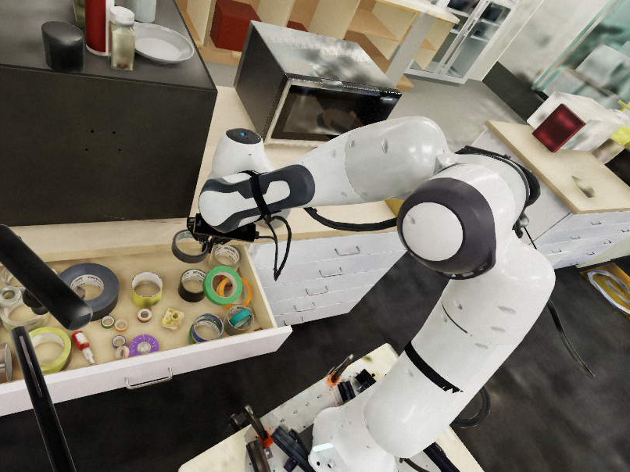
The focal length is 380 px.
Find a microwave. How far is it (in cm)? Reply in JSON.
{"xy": [305, 73], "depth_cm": 129.3}
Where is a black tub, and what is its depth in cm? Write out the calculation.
Pixel: (59, 50)
Opposite edges: (62, 21), (62, 72)
Apparent size = 72 - 21 = 51 px
True size ≈ 8.3 cm
Distance from the camera = focal length * true size / apparent size = 380 * 8.3 / 51 = 61.8 cm
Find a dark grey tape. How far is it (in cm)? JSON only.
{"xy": [177, 237], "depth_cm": 95.7}
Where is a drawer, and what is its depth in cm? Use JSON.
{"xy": [295, 276], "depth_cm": 148.3}
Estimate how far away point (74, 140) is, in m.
0.780
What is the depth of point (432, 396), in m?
0.534
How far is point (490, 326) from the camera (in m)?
0.460
